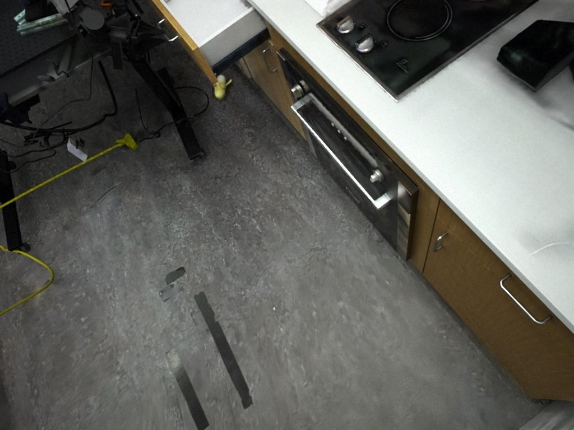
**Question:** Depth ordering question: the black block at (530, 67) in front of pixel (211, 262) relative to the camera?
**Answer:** Yes

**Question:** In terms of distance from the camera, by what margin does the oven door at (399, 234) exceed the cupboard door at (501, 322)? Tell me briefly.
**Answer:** Something like 0.24 metres.

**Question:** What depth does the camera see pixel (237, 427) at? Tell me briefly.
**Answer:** About 1.58 metres.

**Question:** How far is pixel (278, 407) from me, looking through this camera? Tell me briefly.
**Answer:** 1.57 metres, roughly.

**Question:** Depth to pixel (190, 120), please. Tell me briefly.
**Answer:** Approximately 2.18 metres.

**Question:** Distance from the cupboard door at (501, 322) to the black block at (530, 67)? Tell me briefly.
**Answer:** About 0.63 metres, straight-line.

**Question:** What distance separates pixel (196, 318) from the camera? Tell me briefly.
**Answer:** Approximately 1.77 metres.

